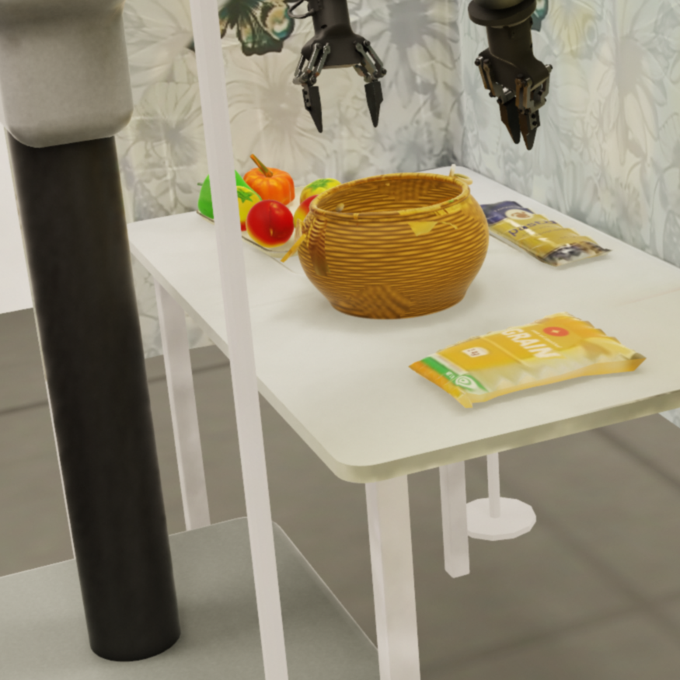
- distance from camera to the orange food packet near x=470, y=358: 5.3ft
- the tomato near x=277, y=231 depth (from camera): 6.9ft
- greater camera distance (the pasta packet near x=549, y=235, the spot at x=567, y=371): the pasta packet near x=549, y=235
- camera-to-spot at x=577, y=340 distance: 5.4ft
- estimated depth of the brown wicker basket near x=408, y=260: 5.8ft
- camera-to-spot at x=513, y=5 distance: 5.2ft
